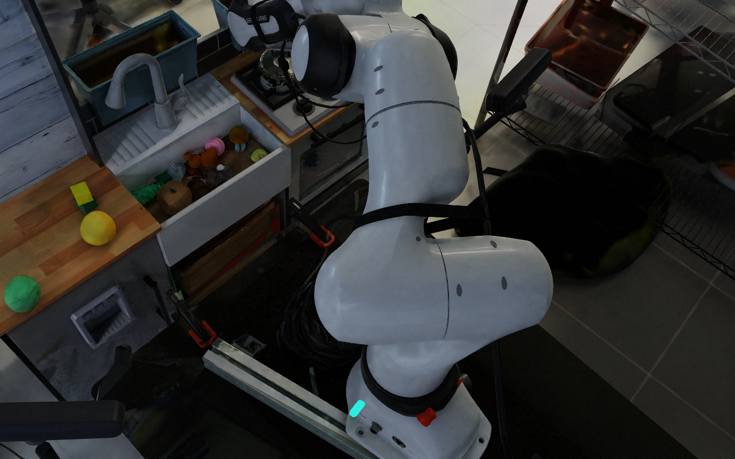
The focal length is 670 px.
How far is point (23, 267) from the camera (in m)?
1.264
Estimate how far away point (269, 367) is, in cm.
105.4
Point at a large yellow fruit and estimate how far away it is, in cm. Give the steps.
Pixel: (98, 221)
Edge pixels: (85, 216), (110, 241)
Size in pixels = √((110 - 85)² + (241 - 216)²) = 35 px
Actual size ≈ 6.5 cm
Depth = focal length · actual size / size in pixels = 670 · 6.5 / 35 = 124.4 cm
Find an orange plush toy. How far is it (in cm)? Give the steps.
Pixel: (210, 154)
Edge pixels: (188, 164), (218, 155)
Size in pixels = √((218 - 188)² + (164 - 155)²) = 31 px
Actual size ≈ 7.0 cm
Depth = focal length · actual size / size in pixels = 670 · 7.0 / 31 = 151.3 cm
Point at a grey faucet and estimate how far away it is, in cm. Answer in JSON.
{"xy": [115, 96], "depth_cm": 130.2}
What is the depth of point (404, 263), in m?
0.671
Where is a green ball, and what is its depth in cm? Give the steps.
Pixel: (28, 289)
Edge pixels: (9, 307), (35, 281)
Size in pixels = √((35 - 9)² + (307 - 281)²) = 37 px
Actual size ≈ 6.1 cm
Depth = focal length · actual size / size in pixels = 670 · 6.1 / 37 = 110.5 cm
